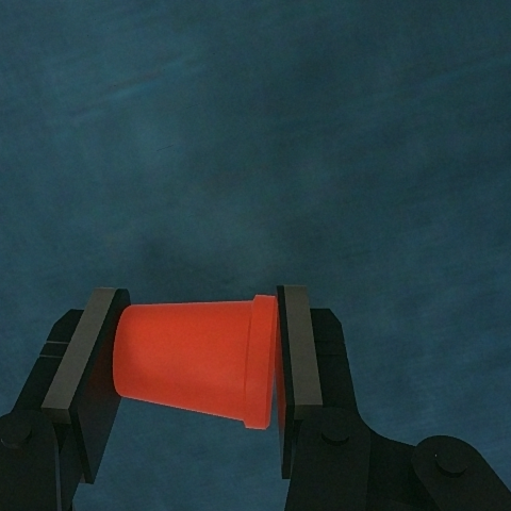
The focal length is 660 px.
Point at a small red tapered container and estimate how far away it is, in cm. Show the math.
Position in the image: (175, 350)
Edge pixels: (112, 354), (274, 362)
Apparent size = sqrt((274 - 112)^2 + (362 - 354)^2) = 162 px
Physical size ≈ 3.4 cm
Distance from the camera = focal length * physical size / apparent size = 660 * 3.4 / 162 = 13.9 cm
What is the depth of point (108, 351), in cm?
13.4
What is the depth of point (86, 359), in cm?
12.7
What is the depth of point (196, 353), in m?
0.135
